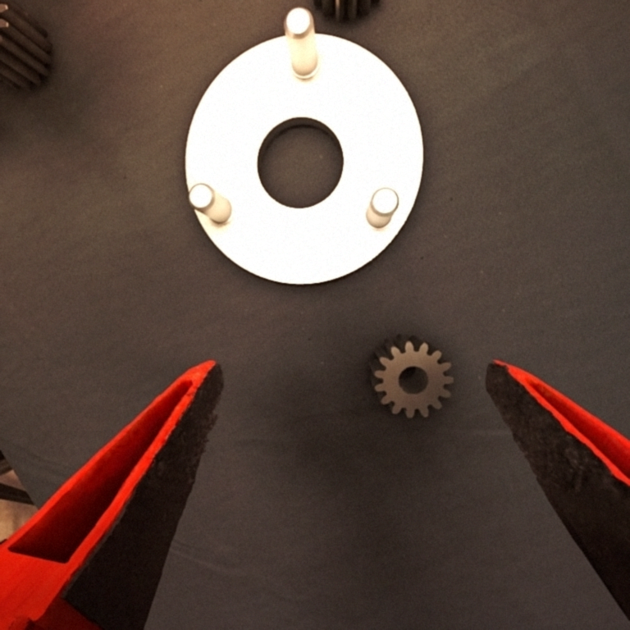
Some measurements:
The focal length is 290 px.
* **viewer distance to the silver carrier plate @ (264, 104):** 16 cm
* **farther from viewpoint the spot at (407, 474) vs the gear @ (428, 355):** the spot at (407, 474)
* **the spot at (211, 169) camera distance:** 17 cm
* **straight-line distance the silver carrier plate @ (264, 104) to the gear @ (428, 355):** 17 cm
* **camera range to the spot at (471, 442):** 18 cm
